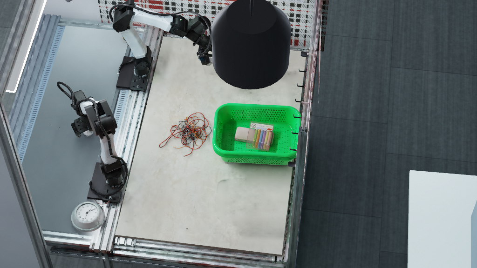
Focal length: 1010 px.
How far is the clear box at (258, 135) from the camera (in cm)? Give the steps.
Real size ≈ 10.5 cm
Edge pixels: (247, 134), (271, 138)
Size in pixels = sqrt((271 - 247)^2 + (138 - 134)^2) = 24 px
Distance = focal length * real size / size in pixels = 1010 * 10.5 / 24 = 441.9 cm
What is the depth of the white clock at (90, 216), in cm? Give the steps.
Real size ≈ 14.3 cm
Edge pixels: (70, 216), (105, 216)
Size in pixels = 105 - 70 = 35 px
Distance = focal length * real size / size in pixels = 1010 * 14.3 / 35 = 412.7 cm
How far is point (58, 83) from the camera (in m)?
4.30
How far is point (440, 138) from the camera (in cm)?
540.7
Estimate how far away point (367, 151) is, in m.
5.36
